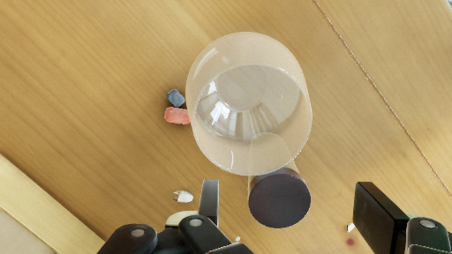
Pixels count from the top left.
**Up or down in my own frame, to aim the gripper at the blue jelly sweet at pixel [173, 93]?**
up

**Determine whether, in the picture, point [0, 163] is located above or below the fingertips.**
above

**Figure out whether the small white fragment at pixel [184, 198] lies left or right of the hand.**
left

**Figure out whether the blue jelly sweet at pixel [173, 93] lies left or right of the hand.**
left

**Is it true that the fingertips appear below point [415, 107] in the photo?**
yes

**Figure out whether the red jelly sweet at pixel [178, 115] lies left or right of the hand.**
left

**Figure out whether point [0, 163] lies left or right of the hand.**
left

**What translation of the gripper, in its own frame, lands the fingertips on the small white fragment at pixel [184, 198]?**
left by 0.070 m; down by 0.076 m; forward by 0.150 m

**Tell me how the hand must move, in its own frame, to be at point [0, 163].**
left by 0.236 m; down by 0.035 m; forward by 0.137 m

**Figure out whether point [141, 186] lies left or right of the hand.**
left

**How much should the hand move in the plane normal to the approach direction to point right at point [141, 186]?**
left by 0.113 m; down by 0.064 m

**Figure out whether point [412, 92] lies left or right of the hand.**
right

